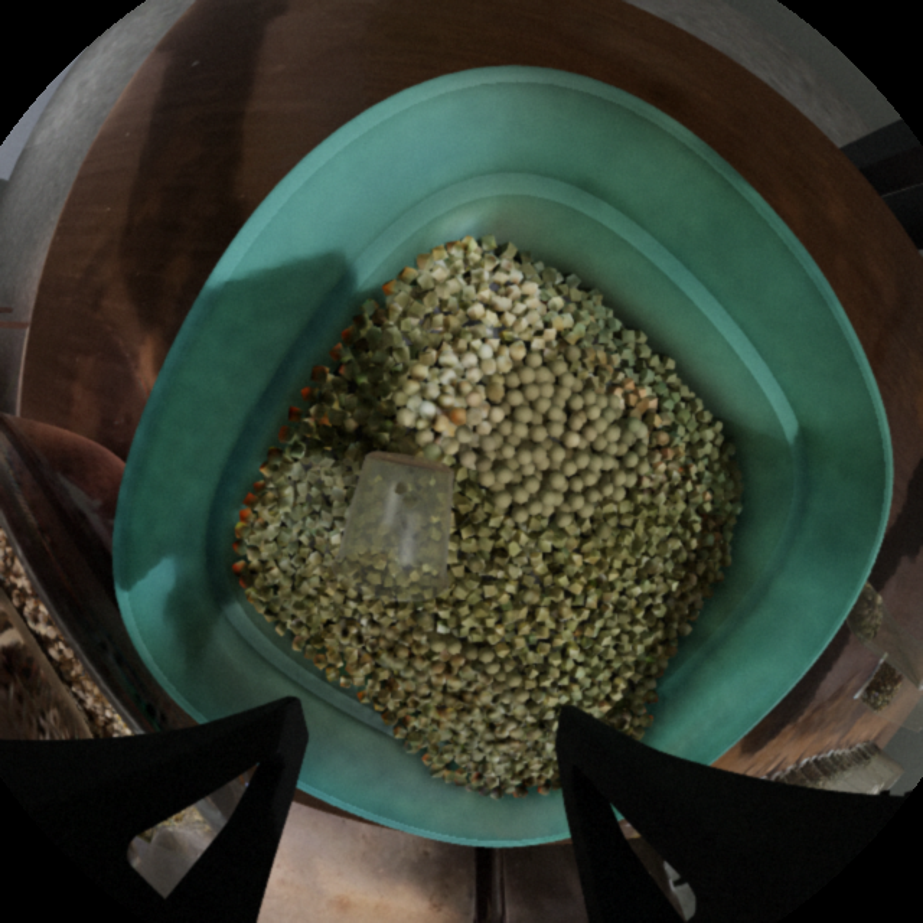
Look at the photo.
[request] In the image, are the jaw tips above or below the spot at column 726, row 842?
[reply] above
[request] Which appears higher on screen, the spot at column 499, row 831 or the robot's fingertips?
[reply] the robot's fingertips
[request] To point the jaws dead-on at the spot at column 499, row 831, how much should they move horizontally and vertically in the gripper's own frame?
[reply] 2.6 cm right; 11.7 cm down
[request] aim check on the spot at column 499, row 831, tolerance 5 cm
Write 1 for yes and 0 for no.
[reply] 0
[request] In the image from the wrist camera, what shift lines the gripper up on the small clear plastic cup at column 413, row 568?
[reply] 0.8 cm left; 2.5 cm up
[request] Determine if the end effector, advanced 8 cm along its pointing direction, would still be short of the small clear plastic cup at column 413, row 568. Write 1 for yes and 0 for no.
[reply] 0
